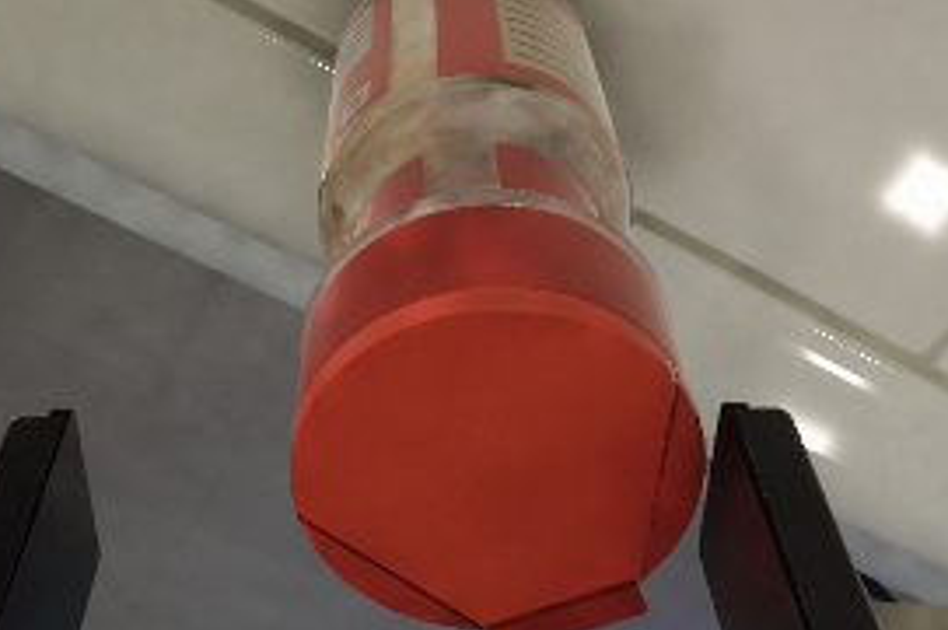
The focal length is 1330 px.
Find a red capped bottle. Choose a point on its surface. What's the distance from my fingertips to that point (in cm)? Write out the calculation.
Where the fingertips would meet: at (399, 441), depth ≈ 15.0 cm
Red capped bottle: at (487, 369), depth ≈ 13.2 cm
Forward = object depth − fingertip depth = 13.2 − 15.0 = -1.8 cm
Right of the fingertips ≈ 0.9 cm
Down from the fingertips ≈ -0.8 cm
Total distance = √(forward² + right² + down²) = √((-1.8)² + 0.9² + (-0.8)²) = 2.2 cm
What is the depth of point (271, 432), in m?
1.42
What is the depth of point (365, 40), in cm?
20.6
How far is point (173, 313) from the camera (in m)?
1.34
